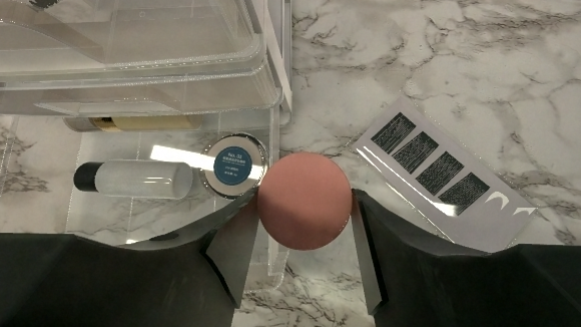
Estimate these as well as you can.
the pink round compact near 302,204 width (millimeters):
55
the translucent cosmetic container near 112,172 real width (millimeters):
32
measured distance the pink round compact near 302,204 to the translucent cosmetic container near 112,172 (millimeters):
180
